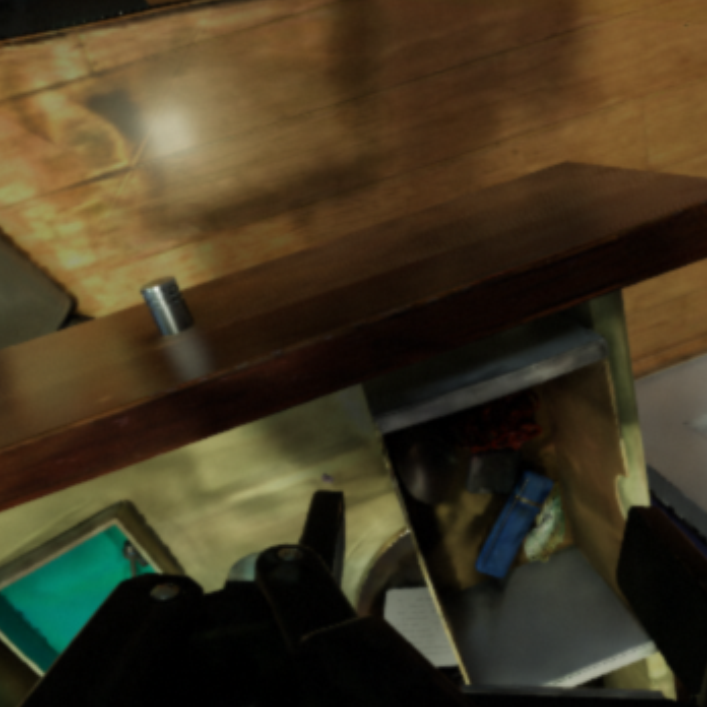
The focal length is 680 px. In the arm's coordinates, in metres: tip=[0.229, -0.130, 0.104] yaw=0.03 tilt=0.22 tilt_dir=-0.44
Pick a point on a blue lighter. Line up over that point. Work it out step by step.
Blue lighter: pixel (490, 561)
Spot straight below the gripper: (418, 423)
Error right in the image ~ 0.061 m
Error up in the image ~ -0.100 m
Image right, in the arm's axes = (cos(yaw), sin(yaw)) = (cos(0.03), sin(0.03)) = (1.000, 0.030)
Image up, in the arm's axes = (-sin(yaw), cos(yaw)) = (-0.030, 1.000)
Move = error right * image right + error up * image up = 0.061 * (1.000, 0.030) + (-0.100) * (-0.030, 1.000) = (0.064, -0.098) m
New position = tip + move = (0.229, -0.130) + (0.064, -0.098) = (0.293, -0.228) m
Distance to move = sqrt(0.064**2 + (-0.098)**2) = 0.117 m
Lined up before moving (within 0.02 m)? 0.117 >= 0.02, so no
